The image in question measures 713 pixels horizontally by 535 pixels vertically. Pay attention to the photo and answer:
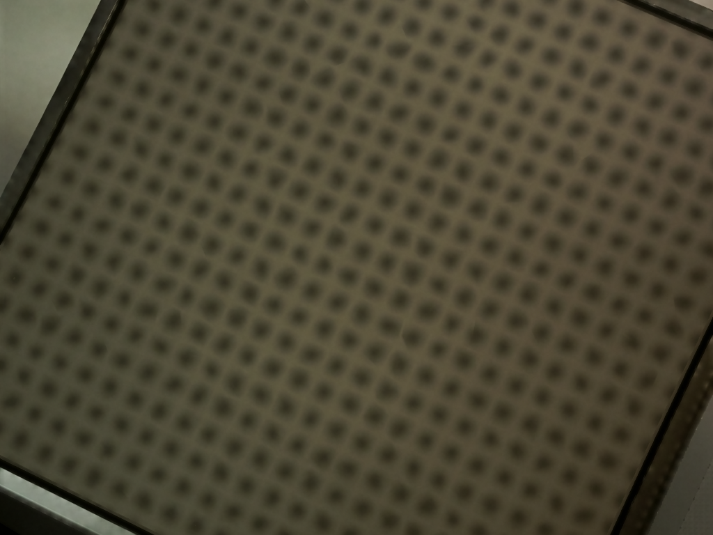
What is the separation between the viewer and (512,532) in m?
0.707

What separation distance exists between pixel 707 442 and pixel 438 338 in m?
0.090

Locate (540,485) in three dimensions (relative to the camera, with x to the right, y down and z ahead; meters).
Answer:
(0.048, 0.057, 0.708)

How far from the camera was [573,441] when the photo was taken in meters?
0.709

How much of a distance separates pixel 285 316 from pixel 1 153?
0.572 metres

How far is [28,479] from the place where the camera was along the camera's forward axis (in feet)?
2.398

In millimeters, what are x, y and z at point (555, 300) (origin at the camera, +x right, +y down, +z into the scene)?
(53, 9, 718)

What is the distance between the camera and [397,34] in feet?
2.426

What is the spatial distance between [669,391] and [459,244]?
6.8 centimetres

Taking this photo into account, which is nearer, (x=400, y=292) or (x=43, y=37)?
(x=400, y=292)

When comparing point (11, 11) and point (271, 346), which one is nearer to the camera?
point (271, 346)

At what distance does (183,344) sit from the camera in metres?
0.731

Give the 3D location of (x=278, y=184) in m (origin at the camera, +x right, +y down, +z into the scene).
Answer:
(-0.021, -0.023, 0.736)

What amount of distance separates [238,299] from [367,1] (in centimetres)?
8.9

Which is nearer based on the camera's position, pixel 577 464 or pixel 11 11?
pixel 577 464

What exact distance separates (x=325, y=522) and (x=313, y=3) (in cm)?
14.3

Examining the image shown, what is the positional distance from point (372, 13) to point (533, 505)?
0.142 meters

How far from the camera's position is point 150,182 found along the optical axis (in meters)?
0.742

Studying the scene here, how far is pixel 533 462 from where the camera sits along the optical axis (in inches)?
27.95

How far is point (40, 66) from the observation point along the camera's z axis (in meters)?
1.283

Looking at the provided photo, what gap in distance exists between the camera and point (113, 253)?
2.427ft
